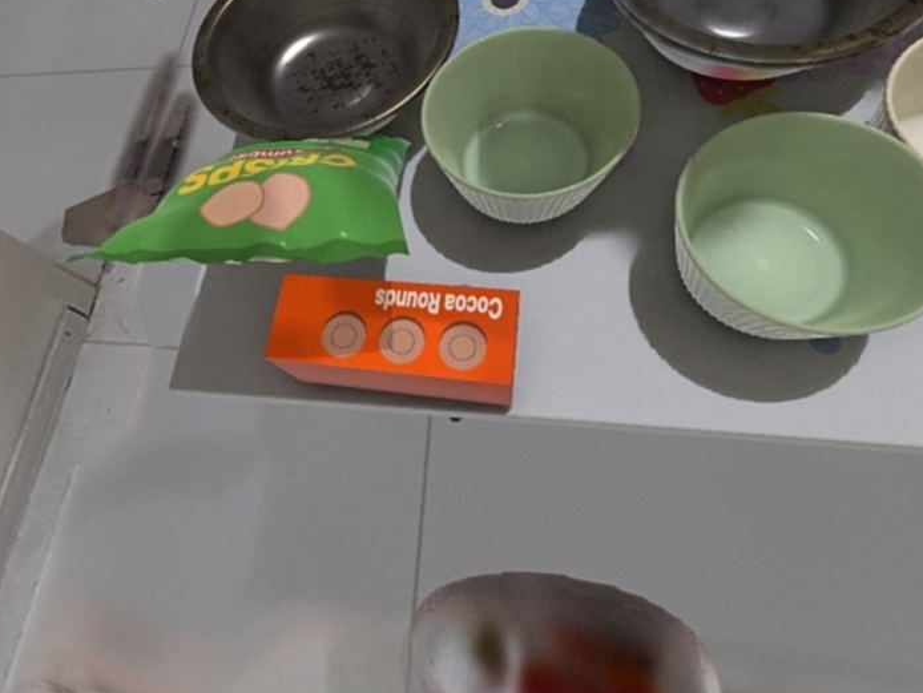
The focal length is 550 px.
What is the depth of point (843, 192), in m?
0.287
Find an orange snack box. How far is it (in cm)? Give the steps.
Position in the image: (367, 325)
Endpoints: (271, 325), (515, 348)
Size in the image = √((515 − 271)² + (348 − 325)²) = 245 px
Actual size ≈ 12.5 cm
Distance from the camera = focal length × actual size / size in the image = 550 × 12.5 / 245 = 28.1 cm
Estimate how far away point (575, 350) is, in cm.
30.9
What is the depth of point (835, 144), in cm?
27.7
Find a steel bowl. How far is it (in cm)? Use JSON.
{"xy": [290, 32], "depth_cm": 43.2}
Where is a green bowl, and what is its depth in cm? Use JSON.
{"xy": [801, 206], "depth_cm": 30.7}
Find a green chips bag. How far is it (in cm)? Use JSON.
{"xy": [269, 209], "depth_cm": 23.5}
